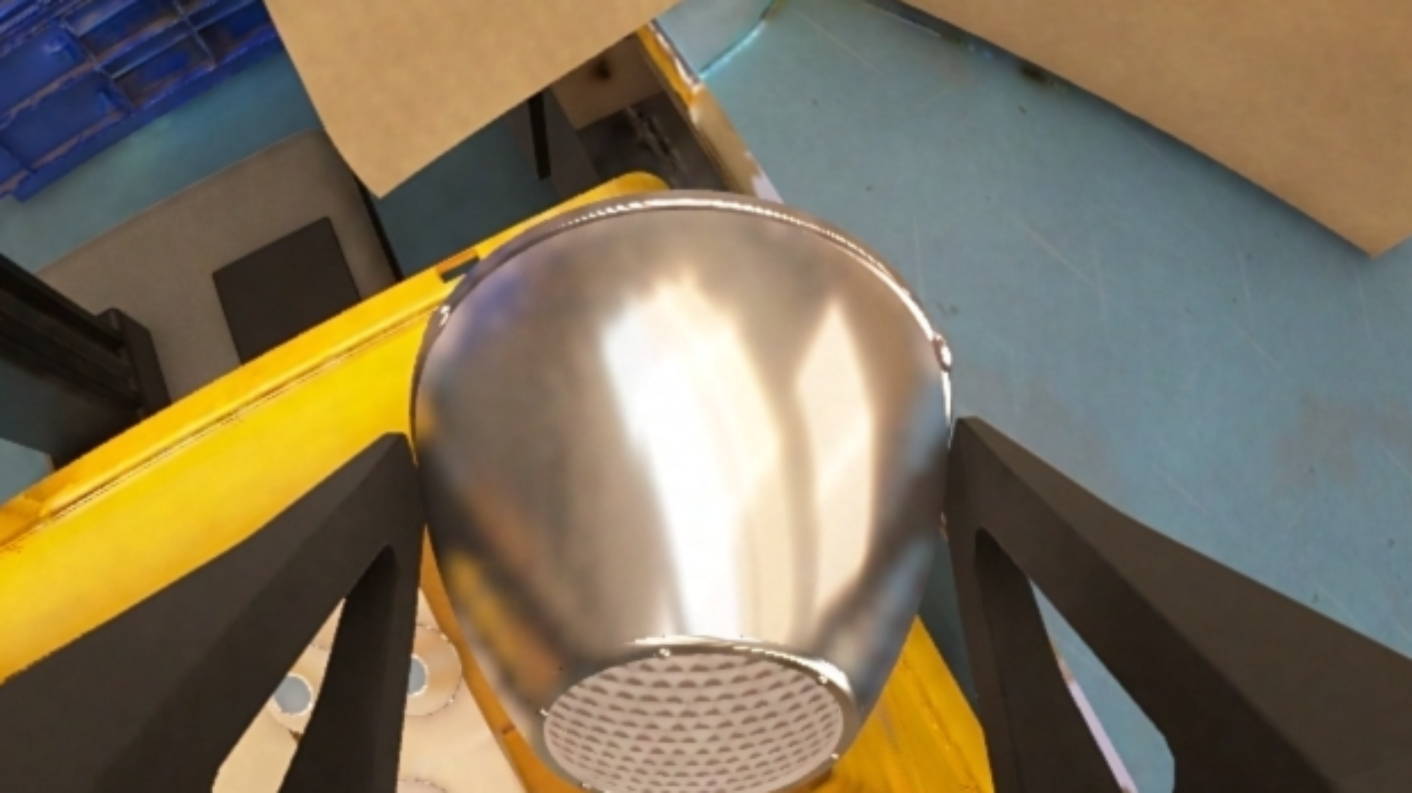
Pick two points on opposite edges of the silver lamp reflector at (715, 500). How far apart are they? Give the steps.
Actual span ≈ 5.5 cm
Endpoints: (420, 500), (943, 500)
Span in pixels = 943 - 420 = 523 px
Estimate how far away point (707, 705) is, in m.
0.113
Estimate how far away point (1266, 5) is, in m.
0.272
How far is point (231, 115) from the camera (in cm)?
116.2
